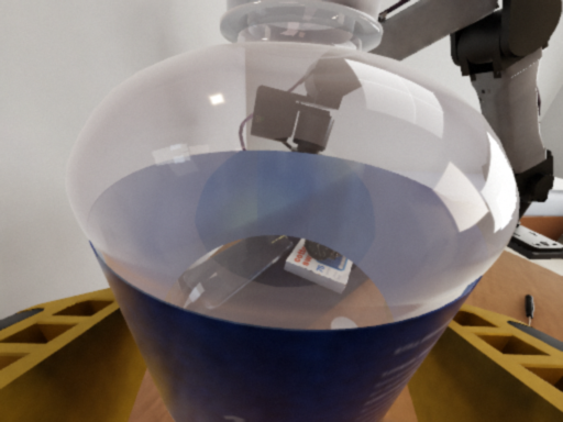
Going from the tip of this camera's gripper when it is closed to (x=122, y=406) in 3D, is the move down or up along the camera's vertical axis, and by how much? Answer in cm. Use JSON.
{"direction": "down", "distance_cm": 2.6}

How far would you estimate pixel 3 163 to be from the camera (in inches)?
3.60

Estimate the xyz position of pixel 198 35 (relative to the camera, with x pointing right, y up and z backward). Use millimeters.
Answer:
(-154, 325, -377)

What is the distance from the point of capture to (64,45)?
11.9 cm

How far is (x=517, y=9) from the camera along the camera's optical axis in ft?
0.807

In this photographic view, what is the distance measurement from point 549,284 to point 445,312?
0.484 metres

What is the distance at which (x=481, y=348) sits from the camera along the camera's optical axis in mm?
48

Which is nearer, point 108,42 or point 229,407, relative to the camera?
point 229,407

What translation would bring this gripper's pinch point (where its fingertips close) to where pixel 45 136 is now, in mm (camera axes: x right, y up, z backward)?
(-126, 74, -19)

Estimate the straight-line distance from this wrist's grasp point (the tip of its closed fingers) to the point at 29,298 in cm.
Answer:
12.7

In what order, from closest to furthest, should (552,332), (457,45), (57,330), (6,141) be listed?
(57,330) → (6,141) → (552,332) → (457,45)

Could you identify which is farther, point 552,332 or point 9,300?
point 552,332

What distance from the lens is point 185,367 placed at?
0.027 metres

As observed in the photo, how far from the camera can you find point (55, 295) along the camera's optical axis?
4.56 inches

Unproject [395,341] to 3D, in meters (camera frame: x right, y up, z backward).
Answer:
(0.013, -0.015, -0.023)

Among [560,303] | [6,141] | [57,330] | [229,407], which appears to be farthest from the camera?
[560,303]

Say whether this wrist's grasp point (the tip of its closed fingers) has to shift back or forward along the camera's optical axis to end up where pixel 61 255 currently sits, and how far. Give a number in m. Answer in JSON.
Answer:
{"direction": "forward", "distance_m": 0.029}

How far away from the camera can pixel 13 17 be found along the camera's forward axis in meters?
0.094

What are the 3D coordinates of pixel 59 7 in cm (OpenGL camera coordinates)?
(-12.6, 11.6, -11.6)

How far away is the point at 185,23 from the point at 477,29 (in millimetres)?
431

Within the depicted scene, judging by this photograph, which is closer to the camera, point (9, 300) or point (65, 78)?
point (9, 300)

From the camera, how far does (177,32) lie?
0.282m

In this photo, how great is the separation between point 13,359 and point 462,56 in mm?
524

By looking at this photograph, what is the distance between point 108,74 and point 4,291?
153 millimetres

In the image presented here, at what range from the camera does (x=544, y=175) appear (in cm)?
36.0

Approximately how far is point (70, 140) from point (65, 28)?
65mm

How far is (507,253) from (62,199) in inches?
23.61
